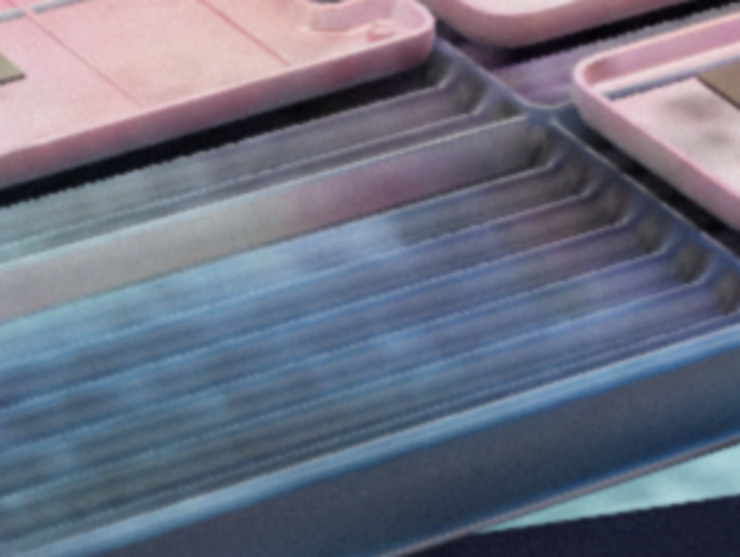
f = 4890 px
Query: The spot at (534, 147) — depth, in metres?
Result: 0.616
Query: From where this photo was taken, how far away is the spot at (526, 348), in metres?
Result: 0.575
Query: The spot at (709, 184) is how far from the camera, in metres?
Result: 0.600
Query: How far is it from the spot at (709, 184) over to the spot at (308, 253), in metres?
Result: 0.050
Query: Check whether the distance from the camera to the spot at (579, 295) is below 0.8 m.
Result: Yes.
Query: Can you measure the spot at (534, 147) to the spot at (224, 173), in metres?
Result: 0.039
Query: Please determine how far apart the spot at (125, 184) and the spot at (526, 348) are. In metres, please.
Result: 0.060
